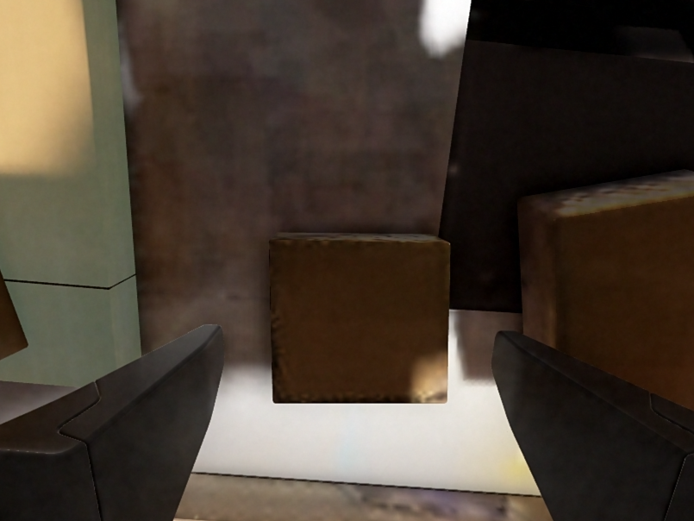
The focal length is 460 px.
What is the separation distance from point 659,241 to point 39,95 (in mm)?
142

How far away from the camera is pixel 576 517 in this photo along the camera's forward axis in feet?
0.26

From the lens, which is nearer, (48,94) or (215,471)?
(48,94)

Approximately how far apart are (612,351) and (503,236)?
3.8 cm

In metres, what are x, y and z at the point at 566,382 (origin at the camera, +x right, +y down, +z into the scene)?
(0.037, 0.021, 0.080)

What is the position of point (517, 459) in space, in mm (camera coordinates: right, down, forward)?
(55, 64, 152)

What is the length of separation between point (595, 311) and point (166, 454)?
0.10 metres

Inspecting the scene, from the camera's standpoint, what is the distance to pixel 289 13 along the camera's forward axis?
0.351ft

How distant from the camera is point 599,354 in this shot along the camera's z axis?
0.387 feet

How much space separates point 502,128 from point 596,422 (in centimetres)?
7.3

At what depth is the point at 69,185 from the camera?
102mm

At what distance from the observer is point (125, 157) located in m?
0.12

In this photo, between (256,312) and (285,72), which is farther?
(256,312)

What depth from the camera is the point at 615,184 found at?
0.392 feet

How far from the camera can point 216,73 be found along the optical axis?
11.1 centimetres

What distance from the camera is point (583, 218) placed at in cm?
10.7

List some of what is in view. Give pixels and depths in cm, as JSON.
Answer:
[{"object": "small wood block", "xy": [381, 329], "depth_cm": 11.6}]

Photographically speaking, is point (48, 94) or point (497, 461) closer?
point (48, 94)
